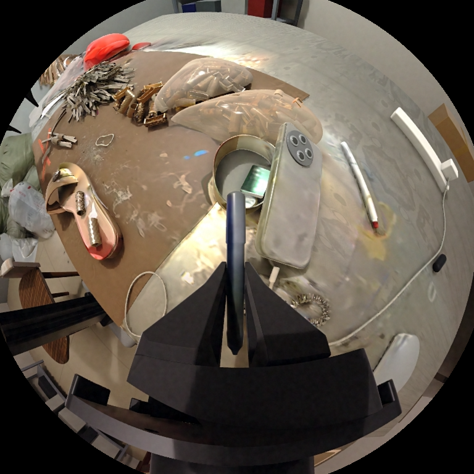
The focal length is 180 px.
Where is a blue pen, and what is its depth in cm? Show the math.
Position in the image: (232, 299)
Edges: (226, 272), (244, 272)
Apparent size = 244 - 226 = 18 px
Actual size ~ 1.1 cm
Depth = focal length * actual size / apparent size = 180 * 1.1 / 18 = 11.0 cm
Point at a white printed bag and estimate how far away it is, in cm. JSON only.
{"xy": [41, 226], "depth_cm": 77.1}
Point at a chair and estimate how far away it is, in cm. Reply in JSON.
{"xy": [47, 296], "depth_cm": 43.9}
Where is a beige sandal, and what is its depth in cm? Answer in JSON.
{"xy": [75, 179], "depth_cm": 18.6}
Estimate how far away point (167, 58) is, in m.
0.241
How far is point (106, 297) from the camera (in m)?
0.181
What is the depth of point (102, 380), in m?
0.768
